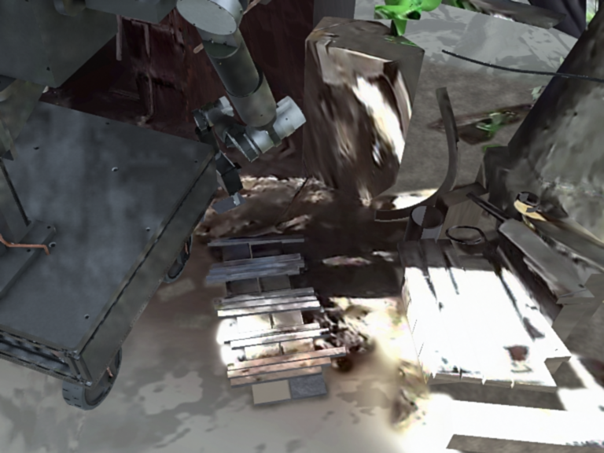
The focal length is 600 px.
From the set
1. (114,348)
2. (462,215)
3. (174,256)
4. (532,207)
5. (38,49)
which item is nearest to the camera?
(38,49)

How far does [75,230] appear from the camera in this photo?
1.12m

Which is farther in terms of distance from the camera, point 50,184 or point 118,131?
point 118,131

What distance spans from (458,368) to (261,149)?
0.63 meters

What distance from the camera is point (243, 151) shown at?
1107 mm

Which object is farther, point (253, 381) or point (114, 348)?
point (253, 381)

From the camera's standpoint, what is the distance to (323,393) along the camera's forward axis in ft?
4.33

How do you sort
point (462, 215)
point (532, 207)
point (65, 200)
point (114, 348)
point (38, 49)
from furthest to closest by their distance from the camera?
point (462, 215)
point (532, 207)
point (65, 200)
point (114, 348)
point (38, 49)

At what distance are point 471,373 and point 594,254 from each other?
1.254 ft

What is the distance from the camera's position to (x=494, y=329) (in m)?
1.34

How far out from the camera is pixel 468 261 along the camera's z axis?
1478 millimetres

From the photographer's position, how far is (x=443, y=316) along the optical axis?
4.477 feet

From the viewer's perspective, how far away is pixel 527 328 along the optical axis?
1.36m

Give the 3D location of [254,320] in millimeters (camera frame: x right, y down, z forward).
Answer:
(-114, 226, 1441)

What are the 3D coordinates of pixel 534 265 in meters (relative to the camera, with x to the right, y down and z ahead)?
(0.522, 0.087, 1.347)

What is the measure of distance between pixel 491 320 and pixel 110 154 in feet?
3.01

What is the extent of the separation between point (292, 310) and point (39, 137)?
0.69m

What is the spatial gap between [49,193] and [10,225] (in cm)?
19.0

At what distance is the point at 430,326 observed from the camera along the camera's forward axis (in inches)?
52.92

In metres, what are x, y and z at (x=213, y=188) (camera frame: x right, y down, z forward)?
(-0.200, -0.086, 1.355)

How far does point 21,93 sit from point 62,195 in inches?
10.70

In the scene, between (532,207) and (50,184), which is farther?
(532,207)

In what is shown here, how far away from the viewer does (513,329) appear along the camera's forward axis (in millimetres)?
1349
